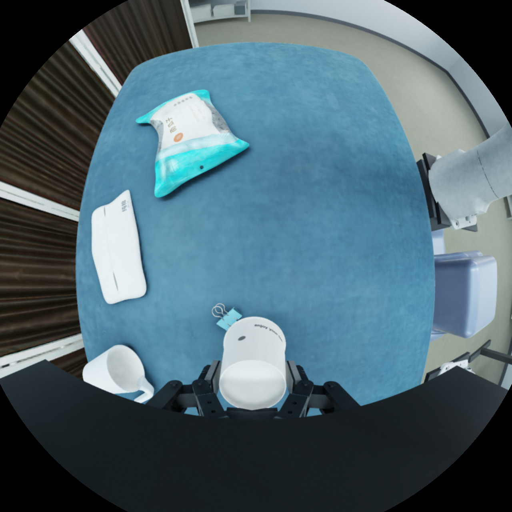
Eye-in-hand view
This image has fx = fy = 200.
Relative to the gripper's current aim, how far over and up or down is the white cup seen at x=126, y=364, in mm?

230 millimeters to the left, 84 millimeters down

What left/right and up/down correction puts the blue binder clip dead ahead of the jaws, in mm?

38 millimeters to the left, 22 millimeters up

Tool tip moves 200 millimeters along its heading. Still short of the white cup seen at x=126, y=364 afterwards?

No

